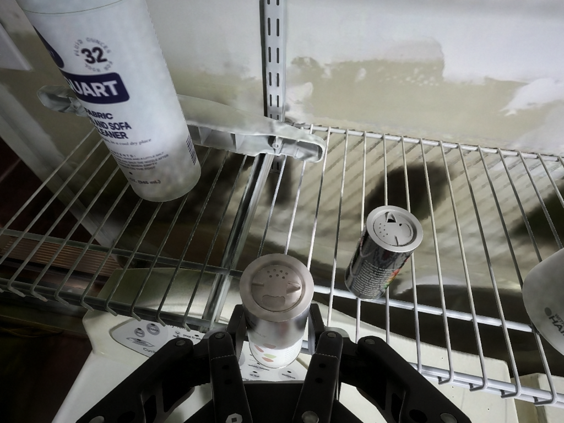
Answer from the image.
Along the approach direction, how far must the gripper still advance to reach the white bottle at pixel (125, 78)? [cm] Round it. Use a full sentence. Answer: Projected onto the approach axis, the distance from the fingertips to the white bottle at pixel (125, 78) comes to 5 cm.
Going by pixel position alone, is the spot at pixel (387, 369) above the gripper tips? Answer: No.
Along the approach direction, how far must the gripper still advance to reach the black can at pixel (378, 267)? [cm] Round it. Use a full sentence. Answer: Projected onto the approach axis, the distance from the fingertips to the black can at pixel (378, 267) comes to 3 cm.
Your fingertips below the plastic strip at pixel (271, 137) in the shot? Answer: Yes.
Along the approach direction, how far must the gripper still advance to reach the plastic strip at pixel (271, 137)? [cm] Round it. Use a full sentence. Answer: Projected onto the approach axis, the distance from the fingertips to the plastic strip at pixel (271, 137) comes to 23 cm.
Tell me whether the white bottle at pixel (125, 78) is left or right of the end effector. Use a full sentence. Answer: In the photo, the white bottle at pixel (125, 78) is found to the left of the gripper.
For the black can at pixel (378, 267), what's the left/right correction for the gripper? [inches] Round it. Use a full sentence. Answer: Laterally, the black can at pixel (378, 267) lies away from the gripper tips by 3 in right.
